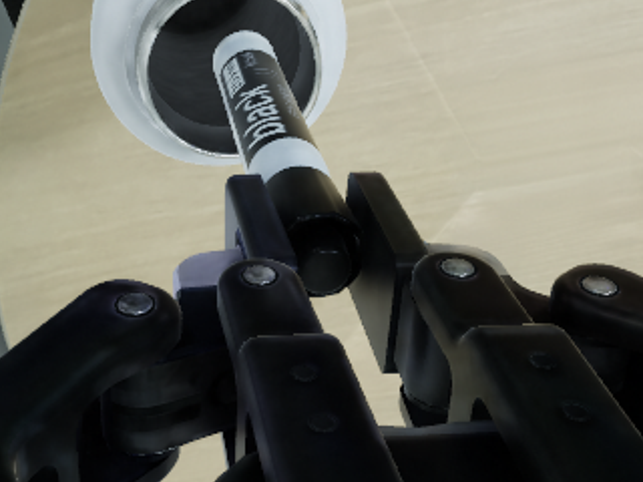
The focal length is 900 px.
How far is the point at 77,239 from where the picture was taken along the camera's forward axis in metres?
0.543

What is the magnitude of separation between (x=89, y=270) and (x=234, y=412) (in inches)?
17.51

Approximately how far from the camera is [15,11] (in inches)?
43.66

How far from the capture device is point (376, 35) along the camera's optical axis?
52.4cm

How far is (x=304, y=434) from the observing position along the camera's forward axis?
9.2cm

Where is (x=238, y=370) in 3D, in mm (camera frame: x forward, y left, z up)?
(111, 11, -16)

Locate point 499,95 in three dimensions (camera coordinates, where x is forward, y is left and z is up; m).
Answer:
(0.557, -0.105, 0.088)

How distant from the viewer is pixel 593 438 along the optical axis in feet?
0.314

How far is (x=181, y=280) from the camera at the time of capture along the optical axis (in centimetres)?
13.7

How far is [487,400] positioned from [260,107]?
4.54 inches

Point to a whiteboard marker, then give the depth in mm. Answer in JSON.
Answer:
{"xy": [254, 117], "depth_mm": 204}

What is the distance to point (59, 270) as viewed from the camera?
21.64 inches

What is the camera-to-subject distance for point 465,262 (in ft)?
0.445
